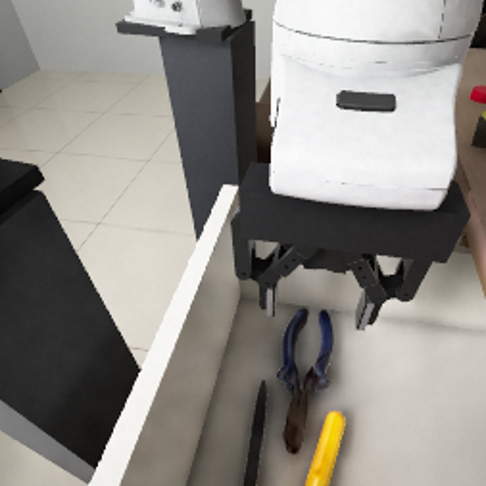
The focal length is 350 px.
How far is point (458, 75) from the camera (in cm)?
13.6
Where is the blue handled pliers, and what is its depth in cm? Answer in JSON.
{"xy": [298, 417], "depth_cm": 32.8}
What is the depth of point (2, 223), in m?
0.278
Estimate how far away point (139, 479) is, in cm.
20.3
